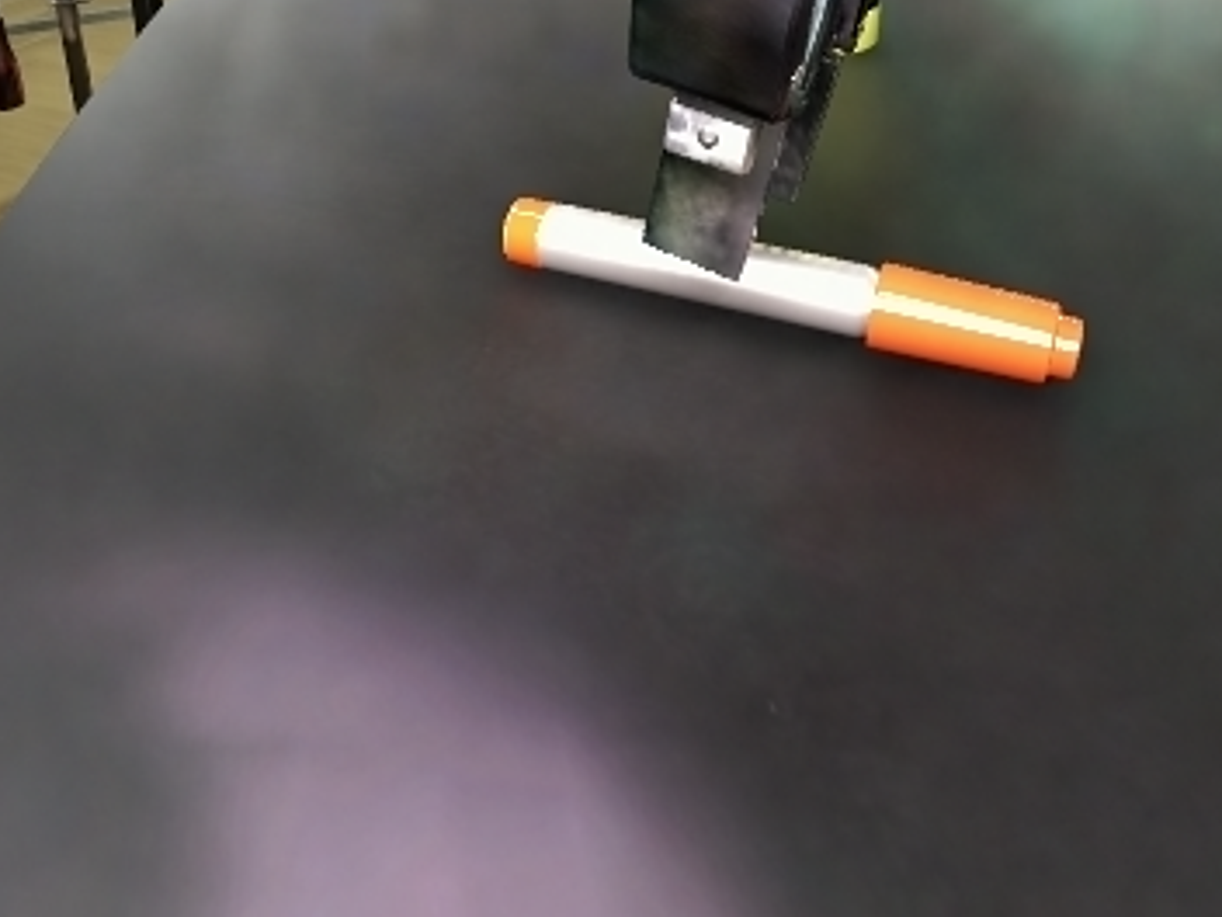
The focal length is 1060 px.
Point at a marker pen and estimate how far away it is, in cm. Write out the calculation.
Pixel: (605, 258)
Endpoints: (503, 229), (870, 303)
Size in pixels = sqrt((870 - 503)^2 + (303 - 229)^2) = 374 px
True size ≈ 9.0 cm
Depth = focal length * true size / size in pixels = 1060 * 9.0 / 374 = 25.5 cm
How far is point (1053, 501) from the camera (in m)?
0.182
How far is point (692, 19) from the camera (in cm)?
15.6
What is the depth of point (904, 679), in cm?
15.0
